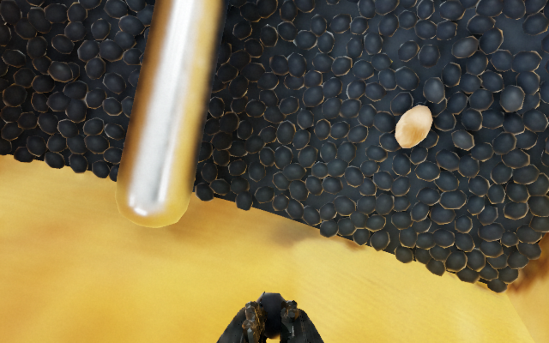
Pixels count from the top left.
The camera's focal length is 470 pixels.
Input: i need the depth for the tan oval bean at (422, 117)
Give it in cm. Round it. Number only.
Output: 17
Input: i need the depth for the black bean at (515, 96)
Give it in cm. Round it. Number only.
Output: 16
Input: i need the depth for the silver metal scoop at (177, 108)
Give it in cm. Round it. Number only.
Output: 14
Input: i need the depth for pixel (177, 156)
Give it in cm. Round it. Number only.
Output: 14
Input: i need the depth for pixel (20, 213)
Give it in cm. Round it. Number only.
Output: 16
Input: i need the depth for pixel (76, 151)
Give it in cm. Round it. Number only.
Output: 19
